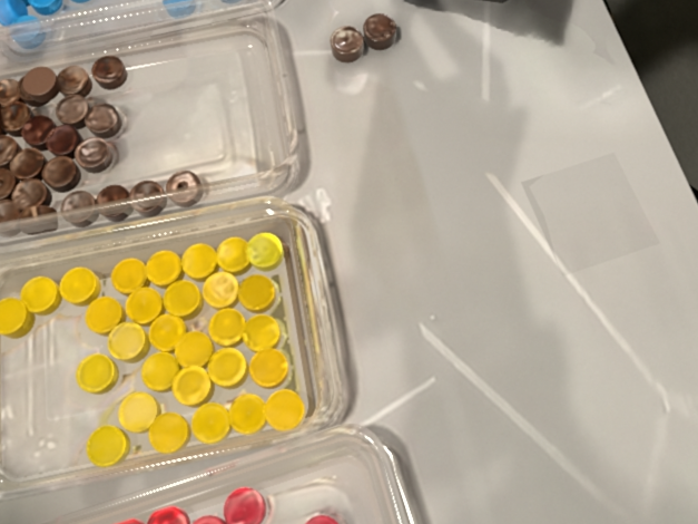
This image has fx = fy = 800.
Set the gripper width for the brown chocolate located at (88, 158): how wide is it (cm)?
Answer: 2.0 cm
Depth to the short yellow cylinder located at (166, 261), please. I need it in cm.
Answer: 41.4 cm
